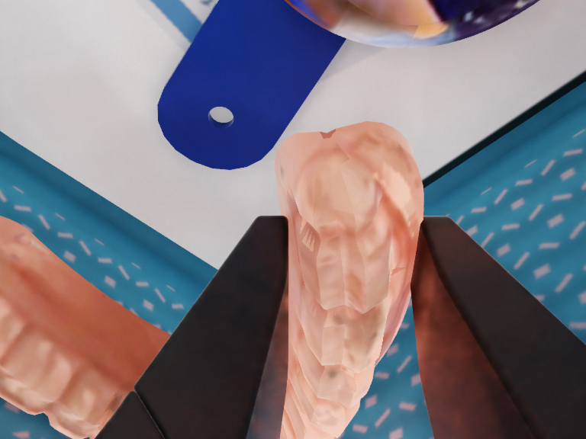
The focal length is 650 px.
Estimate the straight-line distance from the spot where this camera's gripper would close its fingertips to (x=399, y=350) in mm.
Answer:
38

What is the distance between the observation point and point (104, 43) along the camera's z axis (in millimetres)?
116

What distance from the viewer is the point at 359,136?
7.3cm

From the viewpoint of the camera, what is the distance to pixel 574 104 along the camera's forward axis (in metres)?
0.120

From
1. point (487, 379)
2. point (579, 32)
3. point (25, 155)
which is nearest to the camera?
point (487, 379)

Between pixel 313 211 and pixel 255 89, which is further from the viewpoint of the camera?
pixel 255 89

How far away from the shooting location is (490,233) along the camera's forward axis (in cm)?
11.9

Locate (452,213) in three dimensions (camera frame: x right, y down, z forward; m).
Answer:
(0.032, -0.001, 0.130)

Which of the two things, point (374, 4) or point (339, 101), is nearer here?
point (374, 4)

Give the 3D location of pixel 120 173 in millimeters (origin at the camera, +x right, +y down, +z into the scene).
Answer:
(-36, -10, 135)

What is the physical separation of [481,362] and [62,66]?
9.3 cm

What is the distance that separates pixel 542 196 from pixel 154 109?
7.3 cm

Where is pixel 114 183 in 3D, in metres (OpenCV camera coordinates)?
(-0.037, -0.008, 0.137)

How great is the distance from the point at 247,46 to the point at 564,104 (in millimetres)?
59

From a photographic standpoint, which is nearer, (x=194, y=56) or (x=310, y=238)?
(x=310, y=238)

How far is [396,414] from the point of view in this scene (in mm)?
111

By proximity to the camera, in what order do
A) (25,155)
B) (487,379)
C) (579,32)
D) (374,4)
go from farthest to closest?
(25,155), (579,32), (374,4), (487,379)

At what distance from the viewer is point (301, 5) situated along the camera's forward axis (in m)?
0.087

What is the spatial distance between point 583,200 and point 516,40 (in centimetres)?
3.0

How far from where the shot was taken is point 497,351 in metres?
0.060

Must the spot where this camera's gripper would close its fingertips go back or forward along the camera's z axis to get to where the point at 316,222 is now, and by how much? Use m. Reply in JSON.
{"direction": "back", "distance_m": 0.018}

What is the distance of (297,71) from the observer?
0.376 ft

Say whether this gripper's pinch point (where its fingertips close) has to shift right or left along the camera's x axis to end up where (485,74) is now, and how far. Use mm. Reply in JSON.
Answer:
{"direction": "right", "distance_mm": 28}

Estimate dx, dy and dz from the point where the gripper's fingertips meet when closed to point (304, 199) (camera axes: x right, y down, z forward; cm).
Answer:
(-0.5, -0.6, -1.8)

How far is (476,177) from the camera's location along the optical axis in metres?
0.130
